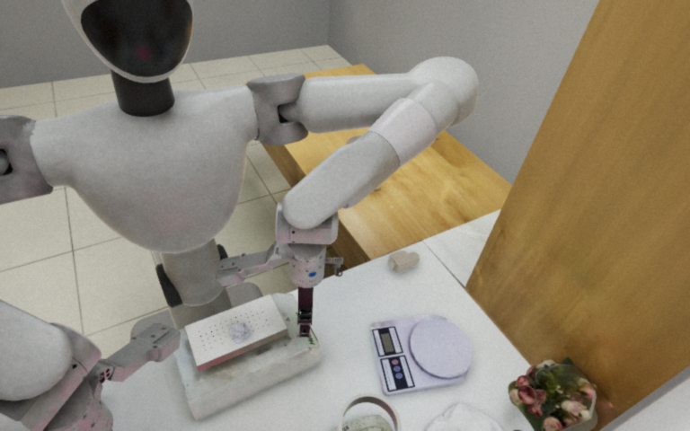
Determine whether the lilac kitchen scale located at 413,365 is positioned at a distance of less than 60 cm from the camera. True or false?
False.
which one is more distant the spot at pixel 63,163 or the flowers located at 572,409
flowers located at 572,409
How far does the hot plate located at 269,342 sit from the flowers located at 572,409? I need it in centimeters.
56.7
